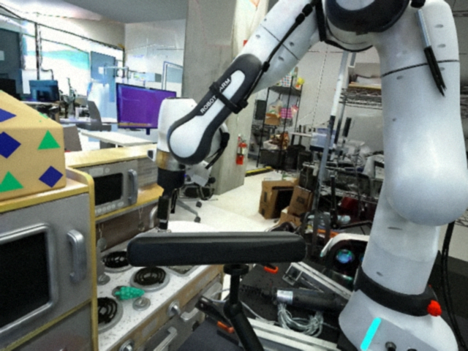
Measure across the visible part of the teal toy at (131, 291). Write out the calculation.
True span ≈ 8.4 cm
Opposite edges: (115, 294), (143, 290)
Span in the image = sqrt((143 - 115)^2 + (294 - 290)^2) = 28 px
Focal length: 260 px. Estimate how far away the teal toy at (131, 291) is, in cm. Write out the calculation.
Distance from the camera = focal length * true span / span in the image = 260 * 8.4 / 28 = 78.0 cm
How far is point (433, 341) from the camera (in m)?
0.459
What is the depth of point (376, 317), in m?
0.485
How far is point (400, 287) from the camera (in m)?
0.471
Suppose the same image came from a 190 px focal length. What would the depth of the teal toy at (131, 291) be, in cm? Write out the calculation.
Distance from the camera = focal length * true span / span in the image = 190 * 8.4 / 28 = 57.0 cm
